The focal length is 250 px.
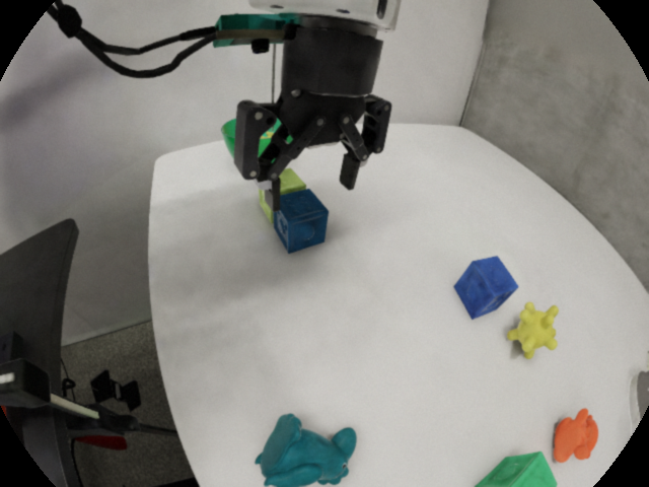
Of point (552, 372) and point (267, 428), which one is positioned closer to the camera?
point (267, 428)

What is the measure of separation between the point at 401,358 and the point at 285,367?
11.7 centimetres

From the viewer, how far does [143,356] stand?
709mm

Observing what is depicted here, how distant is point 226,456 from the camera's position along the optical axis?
147 mm

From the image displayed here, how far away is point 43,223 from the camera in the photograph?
0.370m

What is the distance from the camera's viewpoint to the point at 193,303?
9.83 inches

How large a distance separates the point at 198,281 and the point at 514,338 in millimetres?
400

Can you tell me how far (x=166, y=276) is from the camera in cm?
26.9

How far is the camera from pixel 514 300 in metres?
0.292

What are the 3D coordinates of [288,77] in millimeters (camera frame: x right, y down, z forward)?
(-26, -118, 150)

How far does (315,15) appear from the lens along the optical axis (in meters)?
0.113

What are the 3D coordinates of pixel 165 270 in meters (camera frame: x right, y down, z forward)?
(-0.203, 0.034, 0.275)

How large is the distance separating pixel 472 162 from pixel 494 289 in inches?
21.94

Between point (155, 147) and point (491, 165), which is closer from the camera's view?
point (155, 147)

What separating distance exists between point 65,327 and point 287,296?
3.664ft

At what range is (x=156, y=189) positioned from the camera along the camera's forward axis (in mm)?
394

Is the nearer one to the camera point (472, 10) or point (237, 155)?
point (237, 155)
